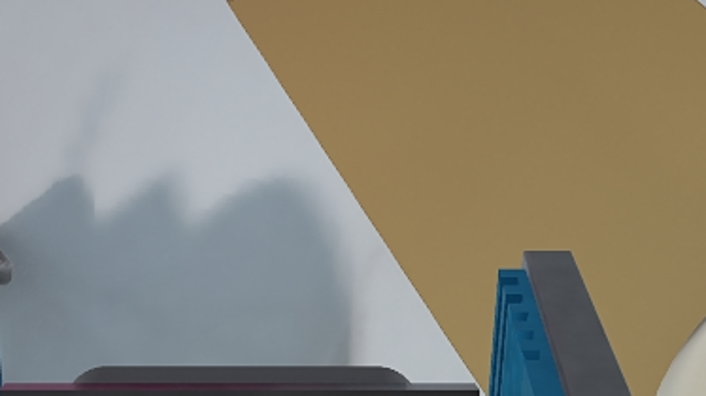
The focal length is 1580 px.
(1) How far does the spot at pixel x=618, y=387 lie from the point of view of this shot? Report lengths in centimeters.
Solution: About 17 centimetres
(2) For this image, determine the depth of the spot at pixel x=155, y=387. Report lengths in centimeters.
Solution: About 9 centimetres
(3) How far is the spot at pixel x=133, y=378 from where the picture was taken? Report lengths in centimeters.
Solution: About 10 centimetres
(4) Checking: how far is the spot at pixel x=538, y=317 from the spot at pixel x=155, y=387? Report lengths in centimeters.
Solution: About 10 centimetres
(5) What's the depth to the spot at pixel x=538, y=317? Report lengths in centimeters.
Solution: About 18 centimetres
